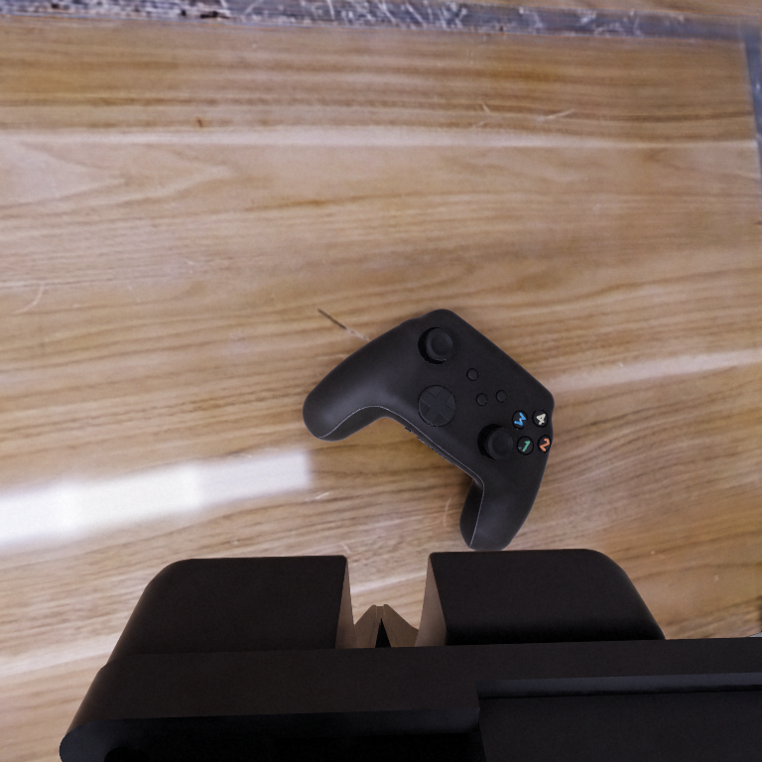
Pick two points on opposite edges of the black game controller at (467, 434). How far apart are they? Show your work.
Real size ≈ 13.7 cm
Opposite edges: (353, 352), (539, 486)
Size in the image = √((539 − 353)² + (486 − 352)²) = 229 px
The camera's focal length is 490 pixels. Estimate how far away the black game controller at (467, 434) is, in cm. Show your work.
Depth = focal length × real size / size in the image = 490 × 13.7 / 229 = 29.3 cm
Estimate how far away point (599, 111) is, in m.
0.361
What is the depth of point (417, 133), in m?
0.323
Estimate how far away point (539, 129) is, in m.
0.347
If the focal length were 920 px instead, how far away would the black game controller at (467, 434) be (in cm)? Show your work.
Depth = focal length × real size / size in the image = 920 × 13.7 / 229 = 55.0 cm
